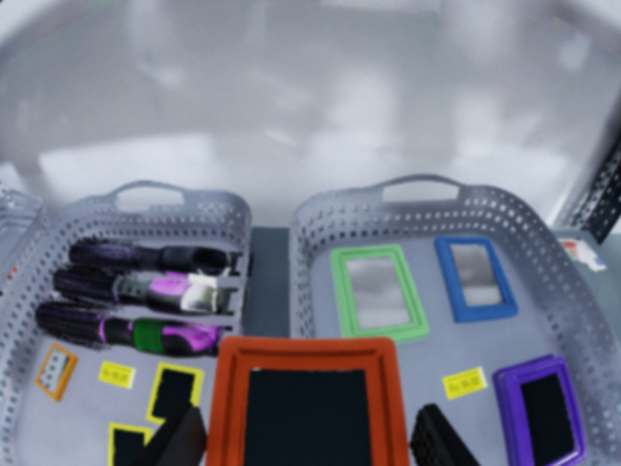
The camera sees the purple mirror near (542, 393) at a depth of 14.6 centimeters.
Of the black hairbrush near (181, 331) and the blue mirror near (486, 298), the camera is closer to the black hairbrush.
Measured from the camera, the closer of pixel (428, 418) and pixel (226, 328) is pixel (428, 418).
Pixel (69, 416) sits 14.9 centimeters from the camera.
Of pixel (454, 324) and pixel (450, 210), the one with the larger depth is pixel (450, 210).
